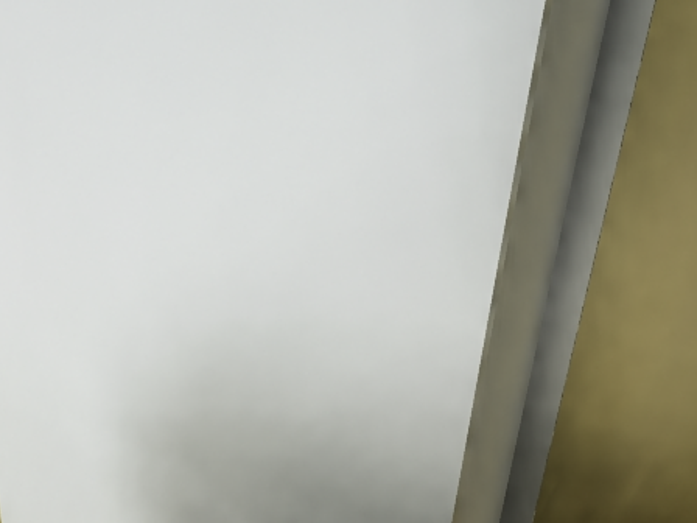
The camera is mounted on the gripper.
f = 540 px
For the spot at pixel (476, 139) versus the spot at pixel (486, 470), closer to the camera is the spot at pixel (476, 139).
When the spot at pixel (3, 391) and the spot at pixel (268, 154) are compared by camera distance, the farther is the spot at pixel (3, 391).
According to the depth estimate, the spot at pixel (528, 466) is 3.9 in from the camera.
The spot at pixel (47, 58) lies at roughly 4.1 in from the camera.
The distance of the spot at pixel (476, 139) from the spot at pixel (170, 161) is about 2.0 in.
